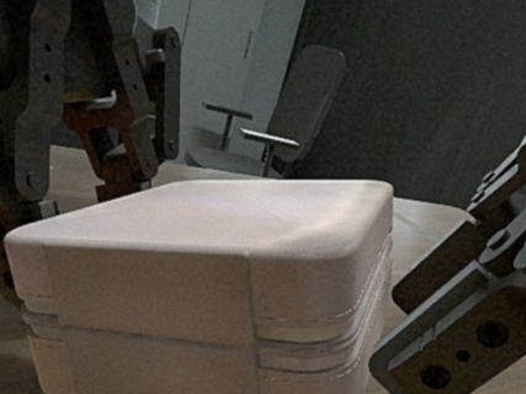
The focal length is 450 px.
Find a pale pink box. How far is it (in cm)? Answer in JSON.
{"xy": [245, 303], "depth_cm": 9.9}
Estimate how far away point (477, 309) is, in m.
0.095
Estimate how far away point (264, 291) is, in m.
0.098
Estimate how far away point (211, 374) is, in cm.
10.8
